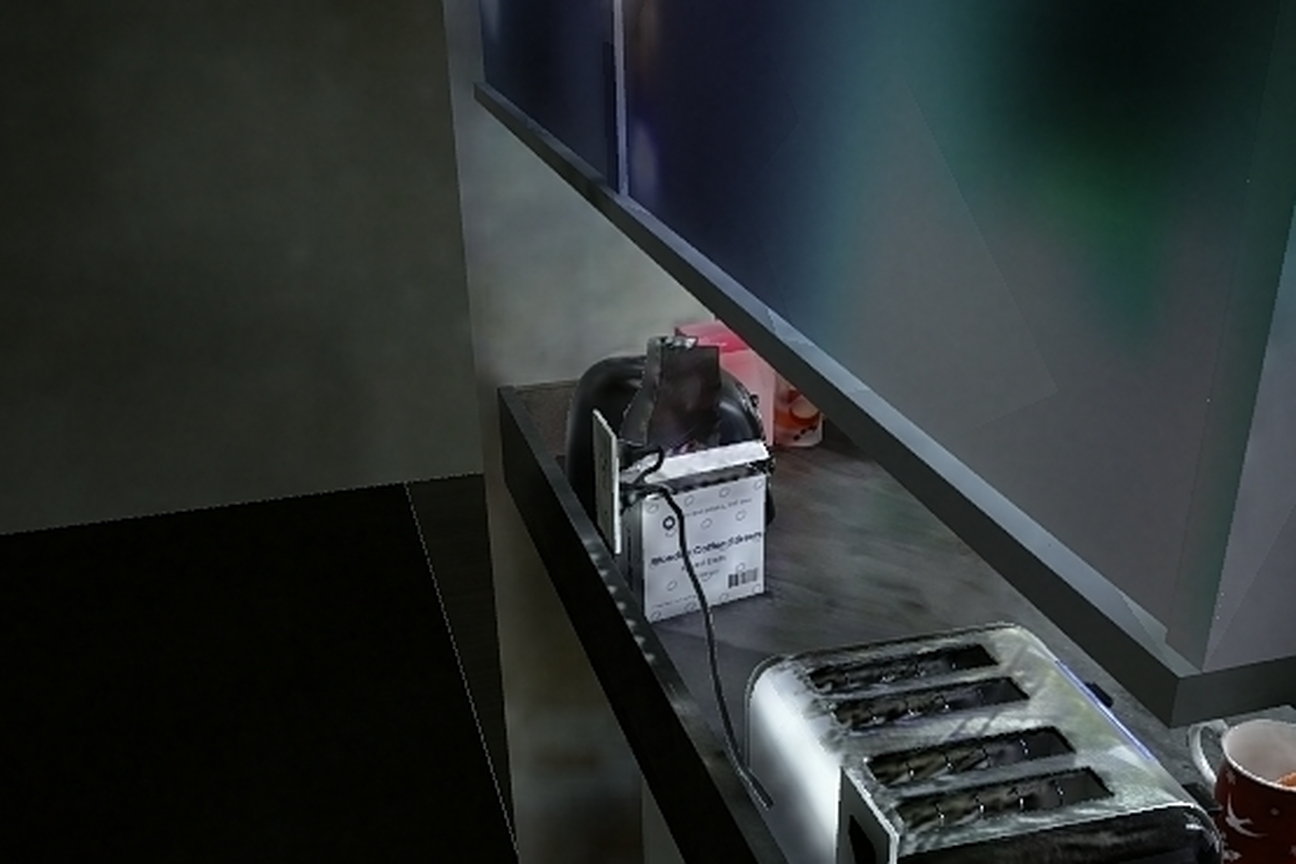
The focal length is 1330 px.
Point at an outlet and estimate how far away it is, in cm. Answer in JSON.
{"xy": [603, 493], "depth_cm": 120.0}
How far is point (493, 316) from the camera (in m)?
1.693
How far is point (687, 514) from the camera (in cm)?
135.1
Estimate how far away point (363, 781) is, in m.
2.572
